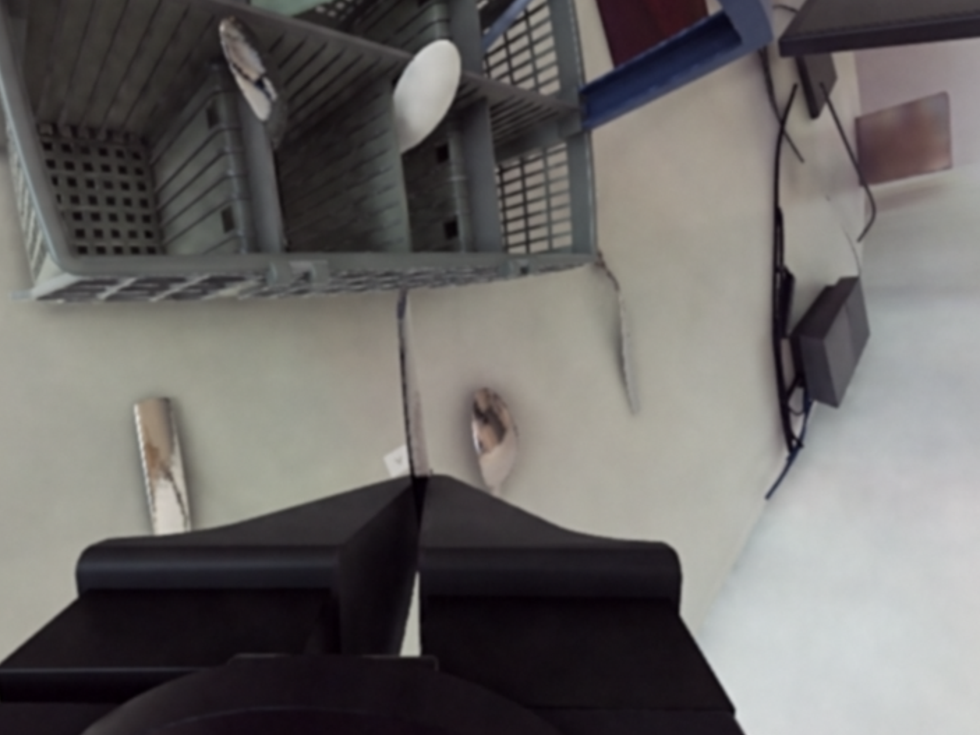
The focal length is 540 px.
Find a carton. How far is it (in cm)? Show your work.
Pixel: (897, 133)
Endpoints: (897, 105), (913, 176)
Size in the image = sqrt((913 - 897)^2 + (176 - 105)^2) = 73 px
Real size: about 14.9 cm
Depth = focal length * real size / size in the image = 540 * 14.9 / 73 = 110.2 cm
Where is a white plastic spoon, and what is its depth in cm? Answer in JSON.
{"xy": [438, 69], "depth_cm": 19.7}
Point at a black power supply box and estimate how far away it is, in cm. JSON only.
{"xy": [837, 318], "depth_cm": 82.3}
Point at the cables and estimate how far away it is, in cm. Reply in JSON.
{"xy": [785, 306], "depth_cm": 77.4}
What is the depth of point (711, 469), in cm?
61.7
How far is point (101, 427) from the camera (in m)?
0.226
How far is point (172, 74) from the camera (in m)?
0.183
